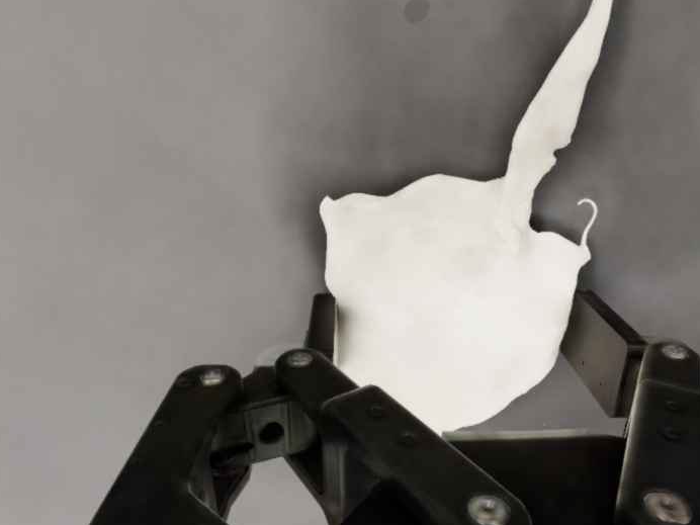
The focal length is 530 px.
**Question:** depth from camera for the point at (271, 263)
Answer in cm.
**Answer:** Estimated at 16.3 centimetres.

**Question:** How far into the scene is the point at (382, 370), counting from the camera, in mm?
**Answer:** 158 millimetres from the camera.

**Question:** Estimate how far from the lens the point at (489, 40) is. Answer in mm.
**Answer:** The camera is 139 millimetres from the point at (489, 40).

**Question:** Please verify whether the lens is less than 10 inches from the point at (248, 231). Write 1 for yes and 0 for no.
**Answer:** 1

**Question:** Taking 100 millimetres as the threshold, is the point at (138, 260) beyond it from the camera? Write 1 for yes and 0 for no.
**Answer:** 1

